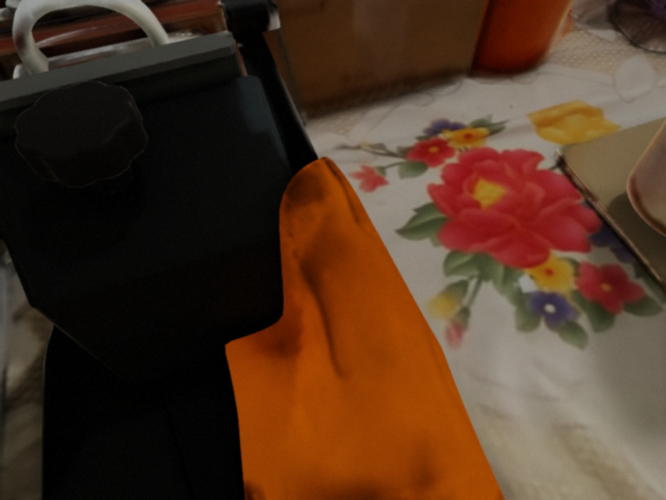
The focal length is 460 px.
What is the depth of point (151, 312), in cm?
20.9
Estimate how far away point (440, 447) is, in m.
0.22
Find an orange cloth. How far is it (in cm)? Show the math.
Position in the image: (364, 347)
Opposite edges: (236, 402), (427, 322)
Apparent size = √((427 - 236)² + (402 - 322)²) = 207 px
Physical size ≈ 10.2 cm
Distance from the camera = focal length · physical size / apparent size = 460 · 10.2 / 207 = 22.7 cm
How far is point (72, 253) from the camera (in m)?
0.19
